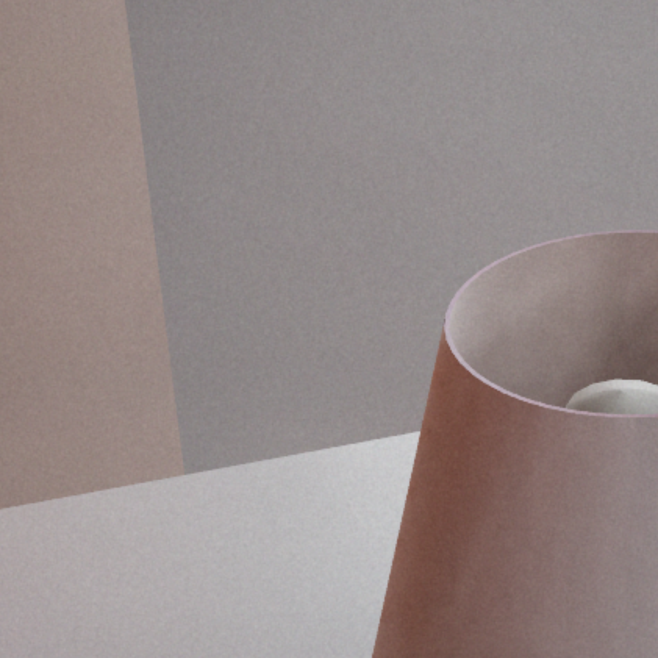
Depth reading at the spot at pixel 114,402? In centimetres, please.
225
Depth reading at the spot at pixel 35,152? In centimetres, please.
210
Depth reading at the spot at pixel 64,219? In centimetres, please.
214
Depth reading at the spot at pixel 458,391? In centimetres, please.
83
Depth reading at the spot at pixel 289,443? In centimetres, please.
295
